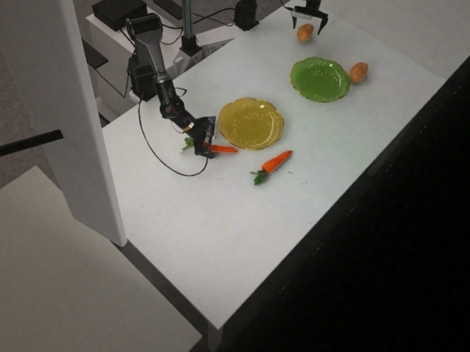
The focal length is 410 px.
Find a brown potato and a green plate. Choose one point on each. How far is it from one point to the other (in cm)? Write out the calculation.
Brown potato: at (308, 29), depth ≈ 178.2 cm
Green plate: at (304, 74), depth ≈ 170.7 cm
Gap in the image plane ≈ 21.8 cm
Depth gap = 178.2 - 170.7 = 7.5 cm
Distance = sqrt(gap in the image plane^2 + depth gap^2) = sqrt(21.8^2 + 7.5^2) = 23.1 cm
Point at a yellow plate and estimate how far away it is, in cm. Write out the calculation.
Location: (246, 122)
Edge pixels: (218, 118), (282, 130)
Size in pixels = sqrt((282 - 218)^2 + (130 - 118)^2) = 65 px
Actual size ≈ 24.2 cm
Distance from the camera = focal length * actual size / size in pixels = 410 * 24.2 / 65 = 152.6 cm
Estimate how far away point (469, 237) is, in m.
2.197
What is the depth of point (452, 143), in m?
2.529
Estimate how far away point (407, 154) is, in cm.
246.7
